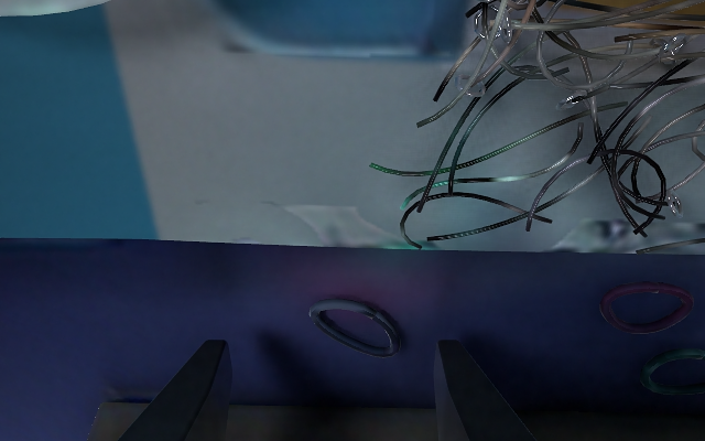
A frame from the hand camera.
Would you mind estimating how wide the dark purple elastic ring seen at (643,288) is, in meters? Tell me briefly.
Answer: Around 0.018 m across.
